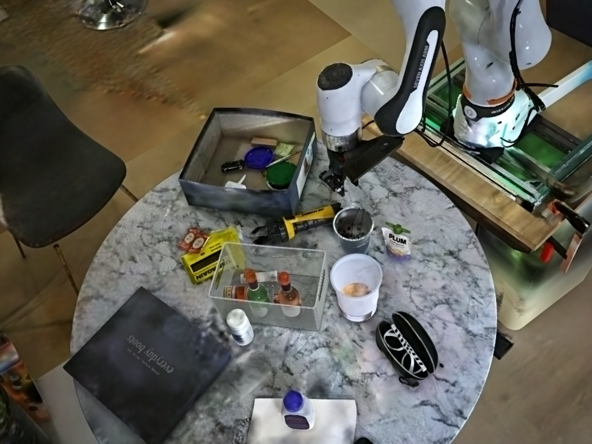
Relative to the camera, the open black spectacle case near [403, 325] sits at a depth of 1.4 meters.
The camera's distance to the fruit puree squeeze pouch near [393, 243] comes out to 1.5 meters.
Between the shoe box near [201, 172] and the dark grey flat box near [119, 359], the distance is 0.6 meters.
Of the dark grey flat box near [119, 359] and the shoe box near [201, 172], the one nearer the lens is the dark grey flat box.
The depth of pixel [105, 171] is 2.2 meters.
The distance between the lens and pixel [337, 171] is 1.4 meters.
Along the optical axis, pixel [47, 214] is offset behind pixel [336, 164] by 0.7 meters.
The depth of pixel [476, 441] is 1.9 meters.
